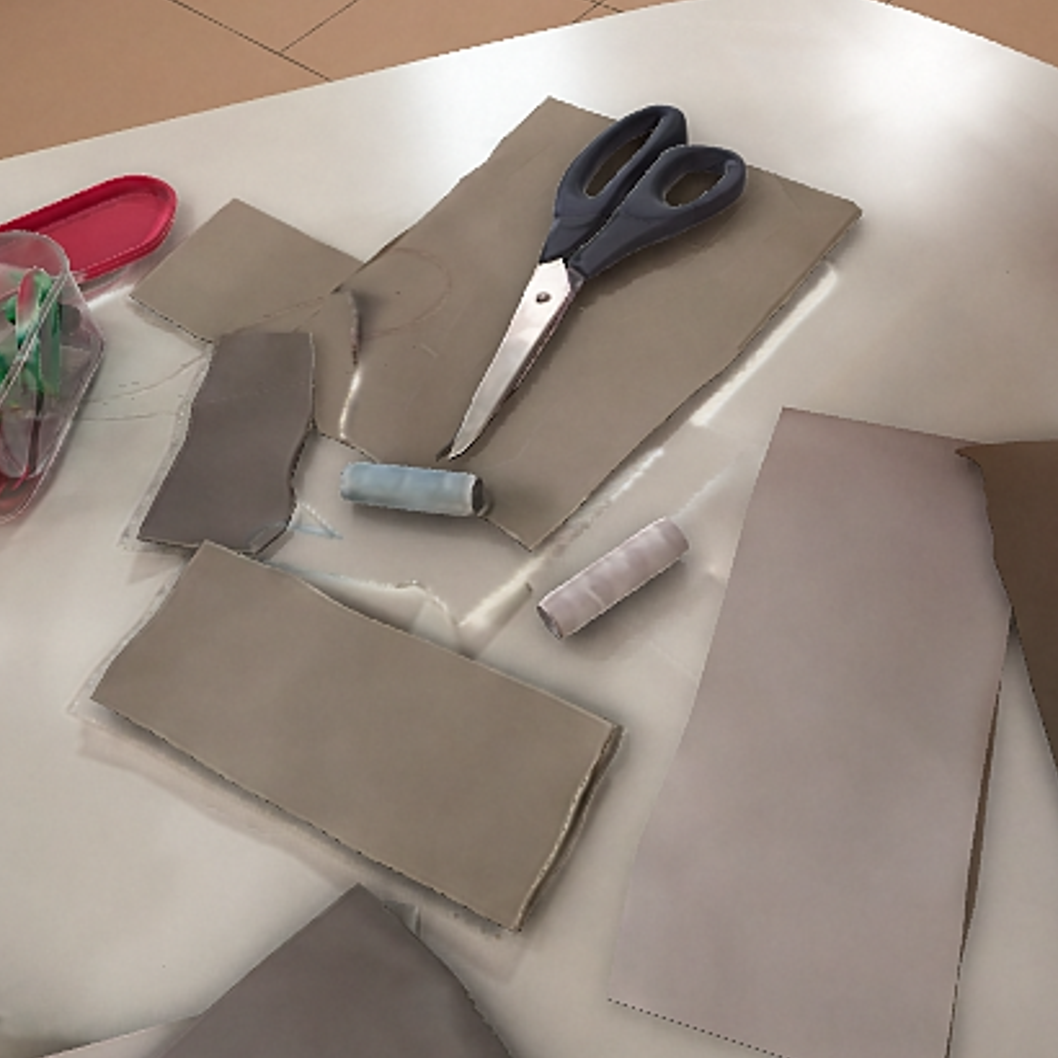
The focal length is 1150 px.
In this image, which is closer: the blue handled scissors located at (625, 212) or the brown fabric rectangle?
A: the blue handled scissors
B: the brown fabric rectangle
B

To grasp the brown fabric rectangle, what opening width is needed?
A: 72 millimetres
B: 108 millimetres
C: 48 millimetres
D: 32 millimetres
A

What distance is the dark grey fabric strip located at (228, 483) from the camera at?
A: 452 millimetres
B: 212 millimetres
A

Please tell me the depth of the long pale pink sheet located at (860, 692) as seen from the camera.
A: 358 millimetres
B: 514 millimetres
A

